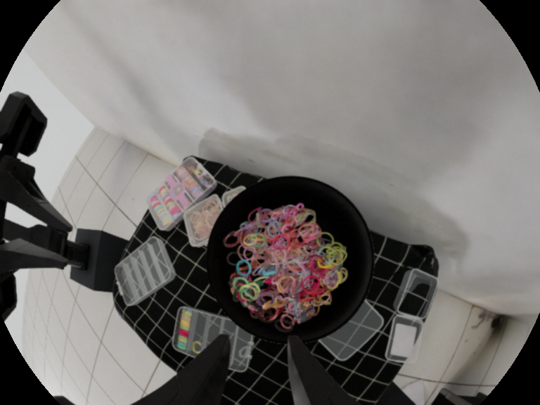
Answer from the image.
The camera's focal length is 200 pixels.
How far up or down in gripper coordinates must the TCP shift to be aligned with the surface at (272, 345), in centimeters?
down 15 centimeters

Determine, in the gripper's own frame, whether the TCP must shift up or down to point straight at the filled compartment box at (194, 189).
up

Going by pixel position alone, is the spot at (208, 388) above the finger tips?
no

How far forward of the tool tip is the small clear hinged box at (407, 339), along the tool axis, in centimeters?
8 centimeters

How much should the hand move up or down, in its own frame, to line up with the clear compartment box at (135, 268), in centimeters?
down 7 centimeters

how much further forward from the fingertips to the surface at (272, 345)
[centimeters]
13 centimeters

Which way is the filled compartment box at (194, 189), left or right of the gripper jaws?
left

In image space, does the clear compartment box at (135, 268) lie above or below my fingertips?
above

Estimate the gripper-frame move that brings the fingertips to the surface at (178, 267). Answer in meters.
left 0.14 meters; down 0.06 meters; forward 0.20 meters

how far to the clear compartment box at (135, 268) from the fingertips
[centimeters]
30 centimeters

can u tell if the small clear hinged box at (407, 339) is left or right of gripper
right

